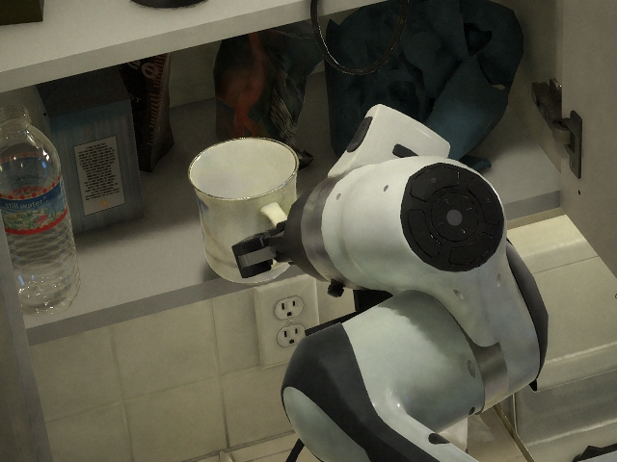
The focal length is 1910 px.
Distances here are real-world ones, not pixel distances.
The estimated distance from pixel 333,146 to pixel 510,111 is 0.18m.
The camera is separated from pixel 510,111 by 1.83m.
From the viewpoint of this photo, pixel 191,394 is 2.10m away.
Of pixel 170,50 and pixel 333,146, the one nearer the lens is pixel 170,50.
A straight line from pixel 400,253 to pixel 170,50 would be 0.40m long.
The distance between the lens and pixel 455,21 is 1.70m.
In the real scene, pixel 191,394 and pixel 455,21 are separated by 0.60m, point to point.
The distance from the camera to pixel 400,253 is 1.21m.
